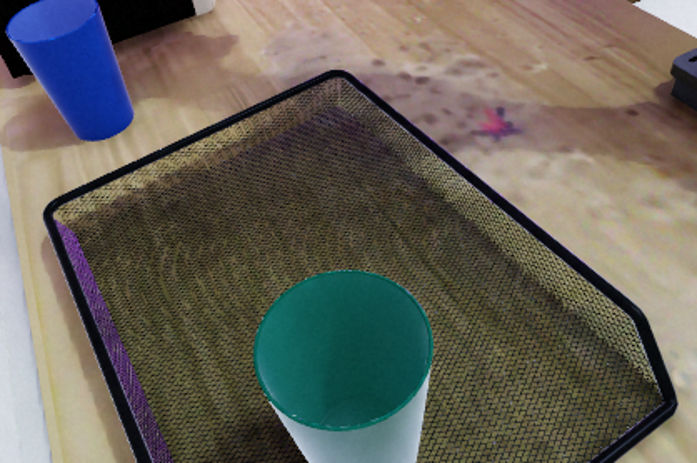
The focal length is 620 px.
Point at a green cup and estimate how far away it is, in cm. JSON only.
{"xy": [369, 417], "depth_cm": 34.4}
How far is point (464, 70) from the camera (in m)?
0.564
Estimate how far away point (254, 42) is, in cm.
64.3
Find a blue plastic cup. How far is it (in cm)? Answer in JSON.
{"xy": [50, 24], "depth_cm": 53.8}
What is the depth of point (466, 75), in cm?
55.9
